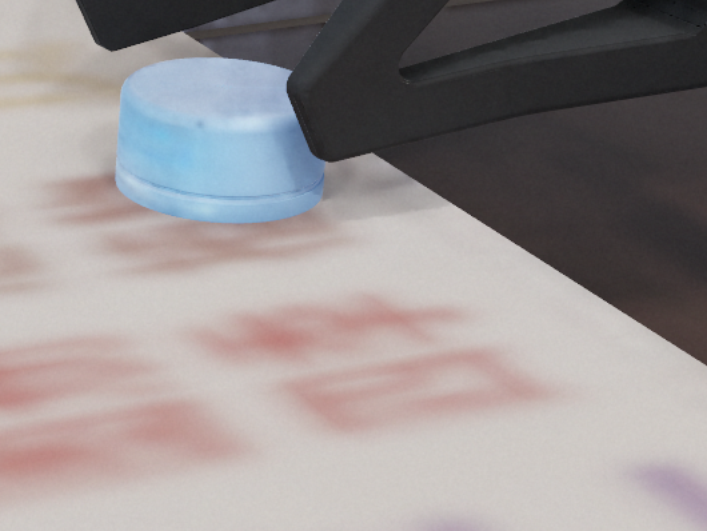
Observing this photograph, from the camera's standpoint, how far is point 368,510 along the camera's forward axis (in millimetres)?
288

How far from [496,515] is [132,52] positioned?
166mm

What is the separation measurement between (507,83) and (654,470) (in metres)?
0.08

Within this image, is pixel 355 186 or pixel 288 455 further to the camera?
pixel 355 186

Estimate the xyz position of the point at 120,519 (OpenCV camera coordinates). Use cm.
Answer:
(-2.5, 2.8, 28.1)

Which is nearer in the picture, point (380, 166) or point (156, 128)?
point (156, 128)

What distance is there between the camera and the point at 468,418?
0.31m

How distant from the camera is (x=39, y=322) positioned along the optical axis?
1.075 feet

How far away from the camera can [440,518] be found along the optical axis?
0.29m

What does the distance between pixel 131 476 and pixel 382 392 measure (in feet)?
0.13

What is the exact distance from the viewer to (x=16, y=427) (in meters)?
0.30

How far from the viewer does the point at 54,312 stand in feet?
1.08

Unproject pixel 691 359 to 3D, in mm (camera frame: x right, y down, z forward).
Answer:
(44, 12, 335)

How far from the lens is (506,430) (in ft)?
1.02

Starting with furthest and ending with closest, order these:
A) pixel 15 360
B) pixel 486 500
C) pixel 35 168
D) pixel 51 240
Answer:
pixel 35 168 → pixel 51 240 → pixel 15 360 → pixel 486 500

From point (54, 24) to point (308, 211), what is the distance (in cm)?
9.2

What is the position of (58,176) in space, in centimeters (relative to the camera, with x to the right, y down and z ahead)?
(-4.3, -1.3, 37.6)

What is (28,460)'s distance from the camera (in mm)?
292

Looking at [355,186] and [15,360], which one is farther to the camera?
[355,186]

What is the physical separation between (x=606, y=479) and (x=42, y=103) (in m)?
0.14

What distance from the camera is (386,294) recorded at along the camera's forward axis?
1.135 ft

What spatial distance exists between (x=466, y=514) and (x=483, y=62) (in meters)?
0.10

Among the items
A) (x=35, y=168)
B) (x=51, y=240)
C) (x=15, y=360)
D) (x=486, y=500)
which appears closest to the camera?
(x=486, y=500)
